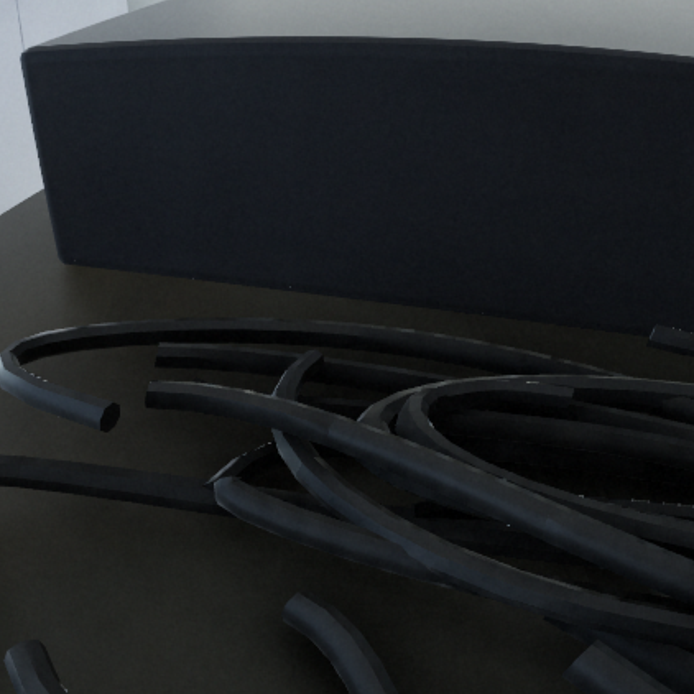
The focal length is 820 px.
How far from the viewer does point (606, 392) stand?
200 millimetres

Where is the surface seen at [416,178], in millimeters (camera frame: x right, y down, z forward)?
(22, -52, 247)

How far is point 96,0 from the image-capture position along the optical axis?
1217mm

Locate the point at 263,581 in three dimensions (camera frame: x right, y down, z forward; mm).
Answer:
(-17, 51, 173)

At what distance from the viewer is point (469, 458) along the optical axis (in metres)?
0.160

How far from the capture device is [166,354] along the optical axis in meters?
0.216

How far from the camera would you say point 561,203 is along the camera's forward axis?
237 millimetres

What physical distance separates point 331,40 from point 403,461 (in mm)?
138

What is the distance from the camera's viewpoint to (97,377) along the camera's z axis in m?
0.243

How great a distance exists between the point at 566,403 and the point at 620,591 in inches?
2.60

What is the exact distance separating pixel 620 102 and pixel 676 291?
61 mm

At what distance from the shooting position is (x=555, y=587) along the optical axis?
0.446ft

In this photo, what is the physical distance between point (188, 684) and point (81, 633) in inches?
1.08

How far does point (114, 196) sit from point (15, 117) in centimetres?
81.5

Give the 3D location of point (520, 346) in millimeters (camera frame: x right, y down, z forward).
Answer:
(54, 0, 251)

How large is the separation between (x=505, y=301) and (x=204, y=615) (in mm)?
144

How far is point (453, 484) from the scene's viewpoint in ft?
0.504

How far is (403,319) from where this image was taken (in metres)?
0.267
